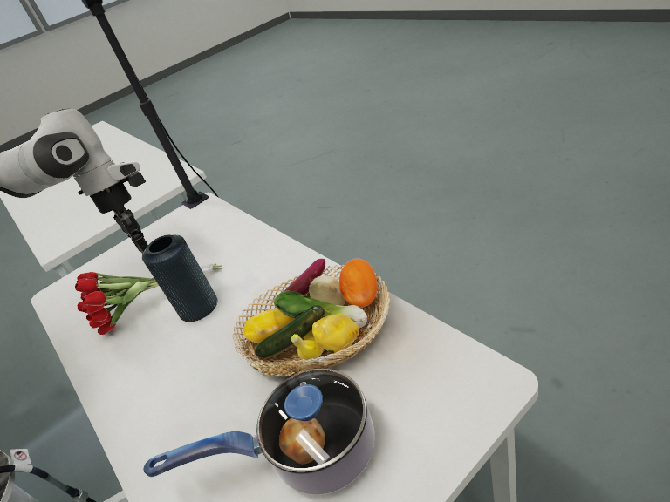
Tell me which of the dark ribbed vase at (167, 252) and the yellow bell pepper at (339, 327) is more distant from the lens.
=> the dark ribbed vase
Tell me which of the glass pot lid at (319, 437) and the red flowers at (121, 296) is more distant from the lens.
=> the red flowers
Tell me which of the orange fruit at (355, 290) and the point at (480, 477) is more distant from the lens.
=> the point at (480, 477)
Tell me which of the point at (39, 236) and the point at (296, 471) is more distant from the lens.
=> the point at (39, 236)
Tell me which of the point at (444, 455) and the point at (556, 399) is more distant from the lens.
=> the point at (556, 399)
